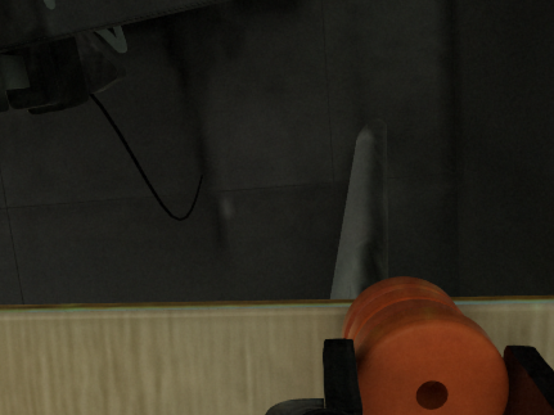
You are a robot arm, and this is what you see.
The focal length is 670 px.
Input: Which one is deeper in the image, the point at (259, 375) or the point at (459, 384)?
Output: the point at (259, 375)
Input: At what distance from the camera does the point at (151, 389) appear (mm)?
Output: roughly 210 millimetres
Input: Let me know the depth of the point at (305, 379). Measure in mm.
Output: roughly 209 millimetres
